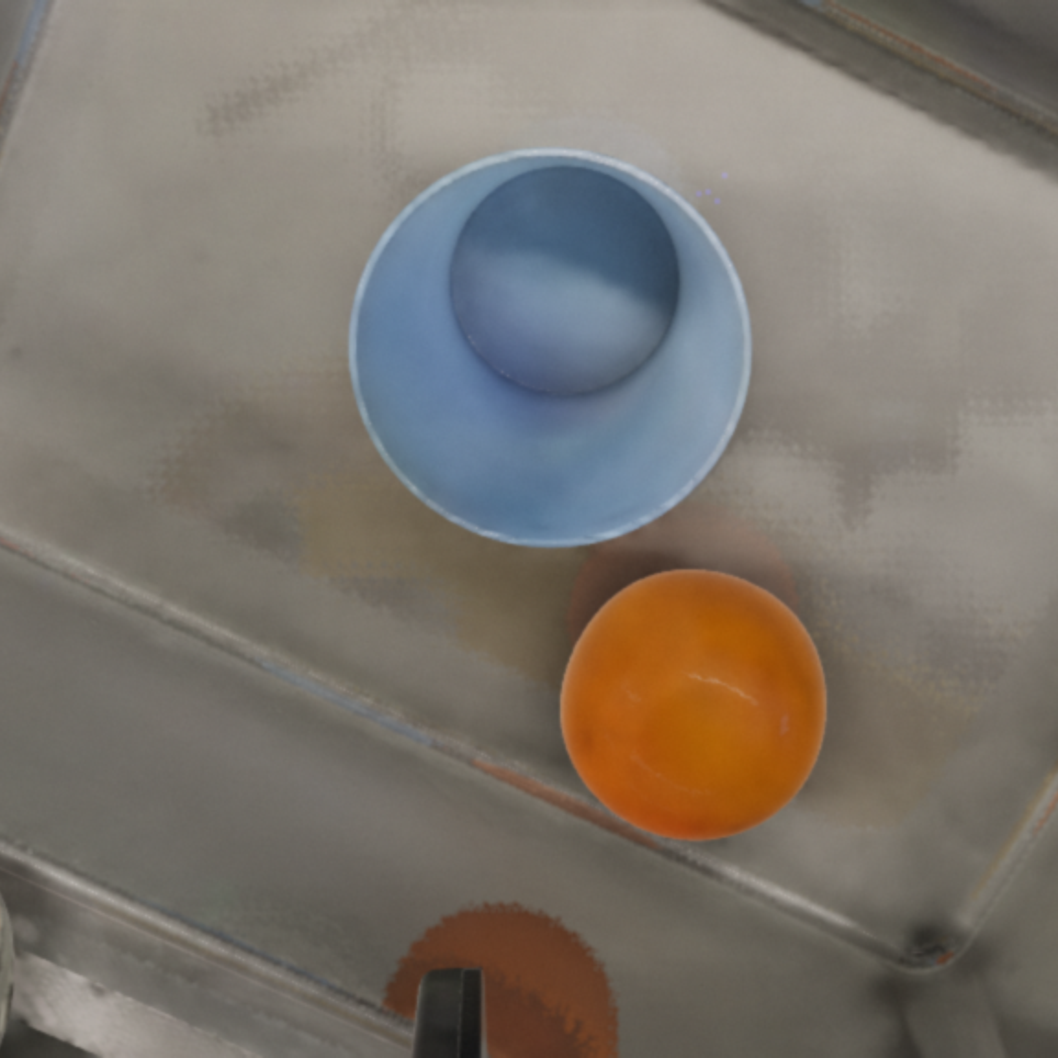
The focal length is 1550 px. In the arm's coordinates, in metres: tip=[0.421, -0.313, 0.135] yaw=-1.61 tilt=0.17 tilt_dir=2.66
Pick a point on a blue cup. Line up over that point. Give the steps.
Blue cup: at (577, 335)
Where the gripper would land: (750, 750)
Gap right in the image: about -0.025 m
Gap up in the image: about 0.056 m
Image right, in the arm's axes = (cos(yaw), sin(yaw)) = (cos(-1.61), sin(-1.61)) = (-0.039, -0.999)
Image up, in the arm's axes = (-sin(yaw), cos(yaw)) = (0.999, -0.039)
Move = gap right * image right + gap up * image up = -0.025 * (-0.039, -0.999) + 0.056 * (0.999, -0.039) = (0.057, 0.023) m
Target = tip + move = (0.421, -0.313) + (0.057, 0.023) = (0.478, -0.290) m
Distance to move = sqrt(0.057^2 + 0.023^2) = 0.061 m
Lined up already (within 0.02 m)? 0.061 >= 0.02, so no
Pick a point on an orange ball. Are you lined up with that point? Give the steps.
Orange ball: at (689, 739)
Where the gripper would land: (750, 750)
Gap right in the image: about -0.009 m
Gap up in the image: about 0.003 m
Image right, in the arm's axes = (cos(yaw), sin(yaw)) = (cos(-1.61), sin(-1.61)) = (-0.039, -0.999)
Image up, in the arm's axes = (-sin(yaw), cos(yaw)) = (0.999, -0.039)
Move = gap right * image right + gap up * image up = -0.009 * (-0.039, -0.999) + 0.003 * (0.999, -0.039) = (0.003, 0.009) m
Target = tip + move = (0.421, -0.313) + (0.003, 0.009) = (0.424, -0.304) m
Distance to move = sqrt(0.003^2 + 0.009^2) = 0.009 m
Lined up (within 0.02 m)? 0.009 < 0.02, so yes
